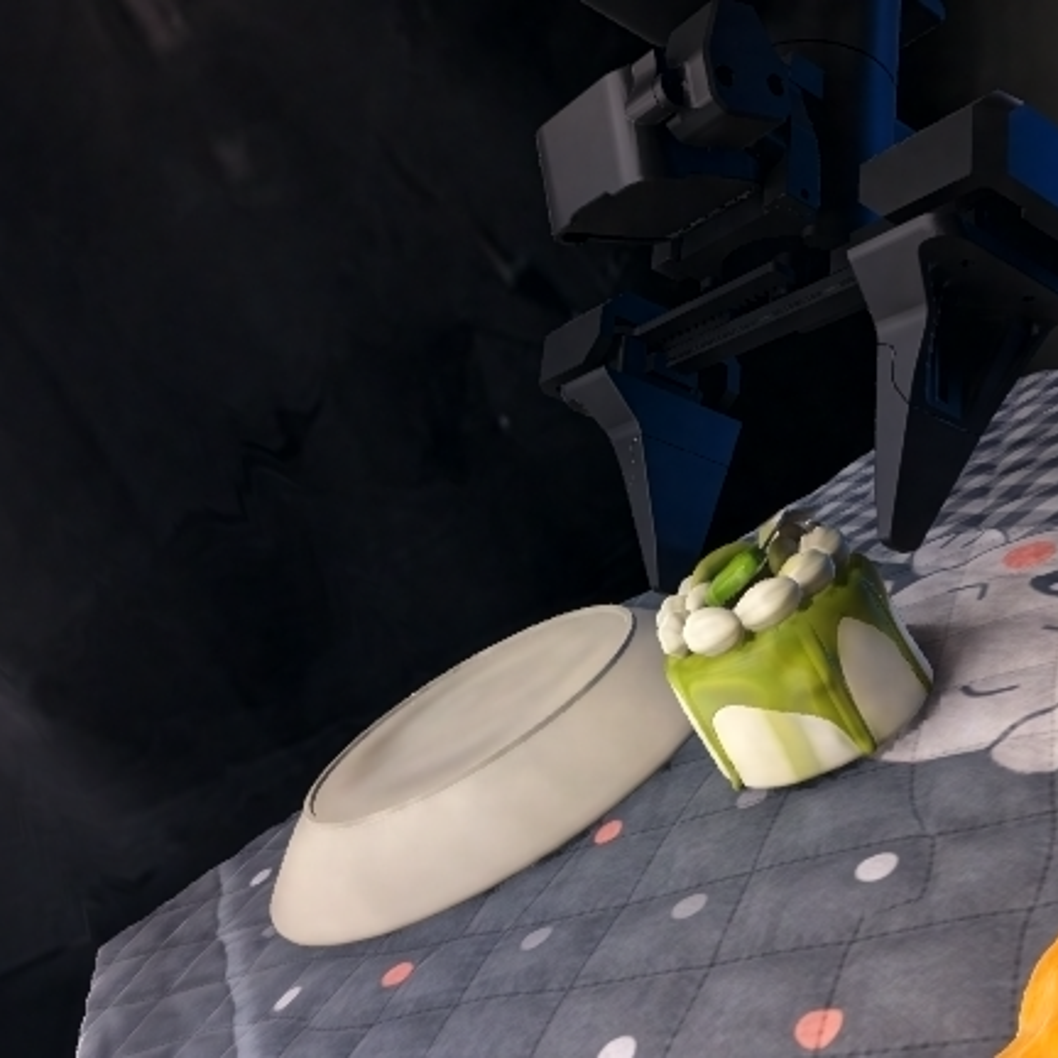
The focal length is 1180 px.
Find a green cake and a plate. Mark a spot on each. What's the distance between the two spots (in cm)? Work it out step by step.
Green cake: at (787, 679), depth ≈ 29.7 cm
Plate: at (574, 709), depth ≈ 38.1 cm
Offset across the image ≈ 5.6 cm
Depth offset = 38.1 - 29.7 = 8.4 cm
Distance = √(offset across the image² + depth offset²) = √(5.6² + 8.4²) = 10.1 cm
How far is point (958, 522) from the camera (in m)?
0.426
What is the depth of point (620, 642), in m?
0.411
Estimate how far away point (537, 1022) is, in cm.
27.0
